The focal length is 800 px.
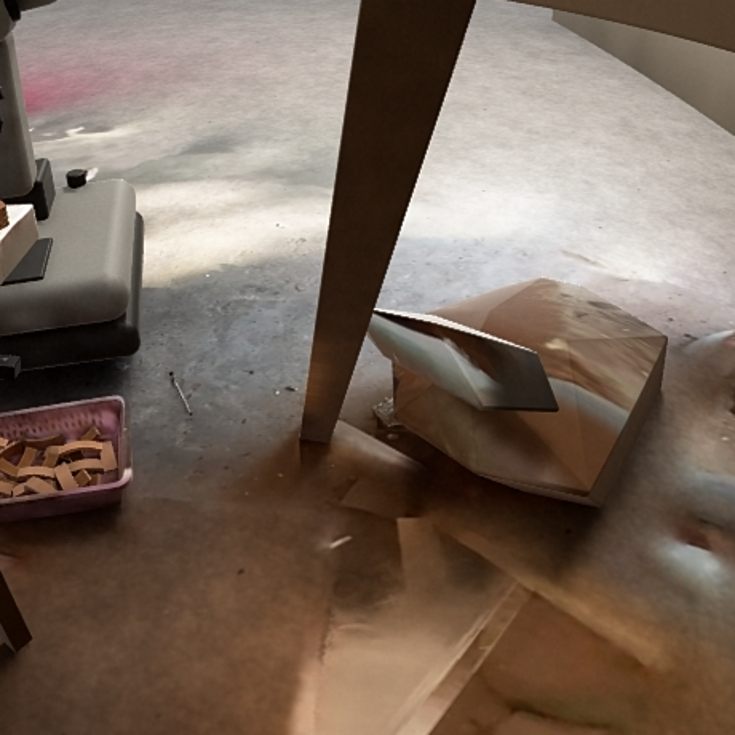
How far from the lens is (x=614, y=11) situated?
233 millimetres

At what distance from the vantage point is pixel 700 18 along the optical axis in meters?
0.217

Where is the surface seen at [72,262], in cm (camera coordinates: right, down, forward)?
(-49.0, -18.2, 126.6)

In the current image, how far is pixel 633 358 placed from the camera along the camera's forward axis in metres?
1.174

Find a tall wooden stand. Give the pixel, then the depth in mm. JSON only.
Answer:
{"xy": [408, 18], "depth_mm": 320}

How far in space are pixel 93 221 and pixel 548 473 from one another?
93.3 cm

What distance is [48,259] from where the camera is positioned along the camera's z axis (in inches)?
50.31

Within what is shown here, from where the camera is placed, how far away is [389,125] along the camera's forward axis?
0.401 meters

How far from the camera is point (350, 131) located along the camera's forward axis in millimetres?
412

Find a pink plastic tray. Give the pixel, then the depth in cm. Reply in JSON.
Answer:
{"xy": [85, 499], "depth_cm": 105.3}

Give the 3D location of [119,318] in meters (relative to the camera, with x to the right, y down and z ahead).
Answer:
(-0.411, -0.085, 1.281)

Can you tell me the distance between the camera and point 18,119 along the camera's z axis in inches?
46.71

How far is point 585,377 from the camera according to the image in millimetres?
1087
